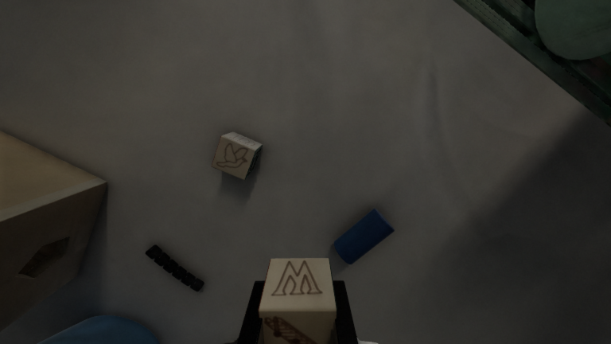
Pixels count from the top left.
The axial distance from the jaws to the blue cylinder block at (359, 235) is 9.7 cm.
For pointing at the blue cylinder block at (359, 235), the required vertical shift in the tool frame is down.
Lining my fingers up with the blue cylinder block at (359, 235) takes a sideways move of 5.6 cm to the right.
